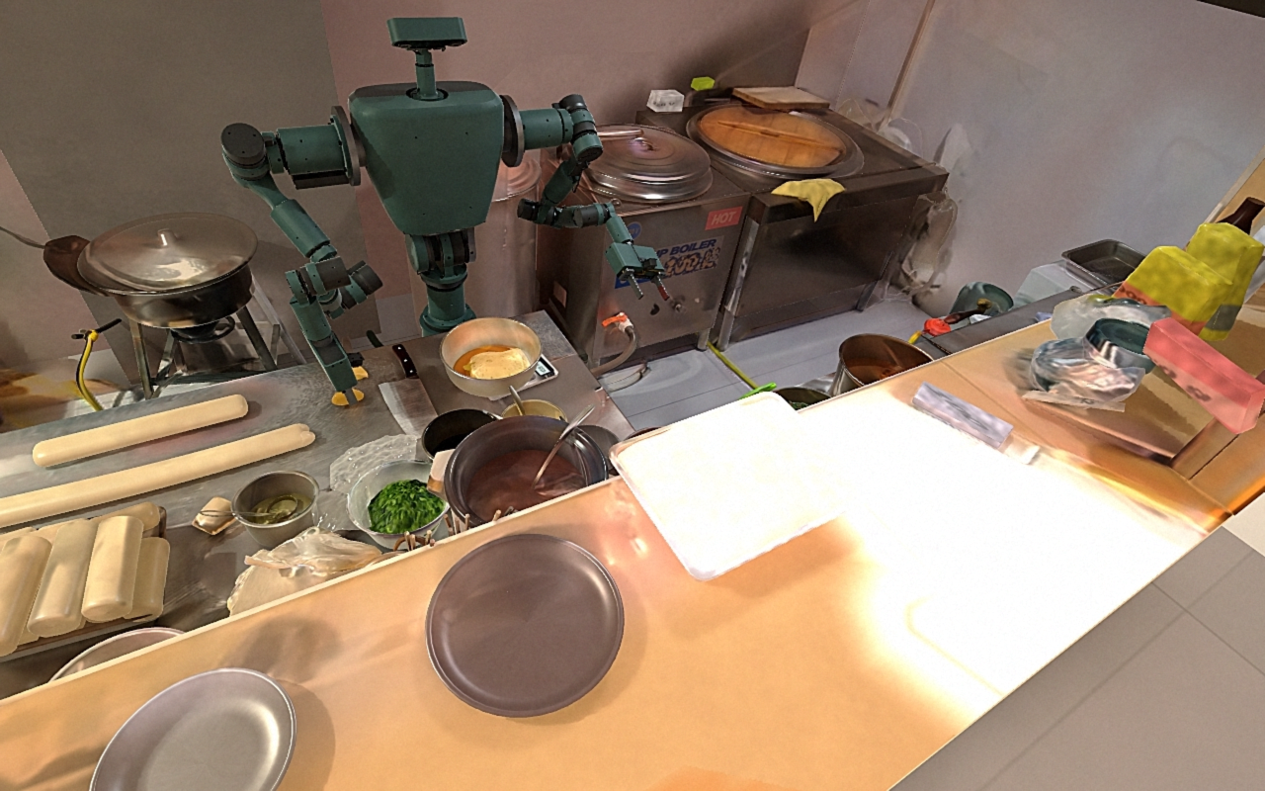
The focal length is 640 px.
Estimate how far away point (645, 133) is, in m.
2.567
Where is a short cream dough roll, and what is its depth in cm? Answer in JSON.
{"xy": [137, 427], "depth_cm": 122.7}
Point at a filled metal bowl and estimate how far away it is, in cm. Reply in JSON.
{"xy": [501, 350], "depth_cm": 151.5}
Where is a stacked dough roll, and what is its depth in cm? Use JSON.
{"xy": [110, 547], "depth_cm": 93.9}
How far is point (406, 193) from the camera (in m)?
1.469
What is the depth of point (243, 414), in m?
1.309
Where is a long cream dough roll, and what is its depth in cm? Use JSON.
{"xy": [95, 491], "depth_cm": 111.5}
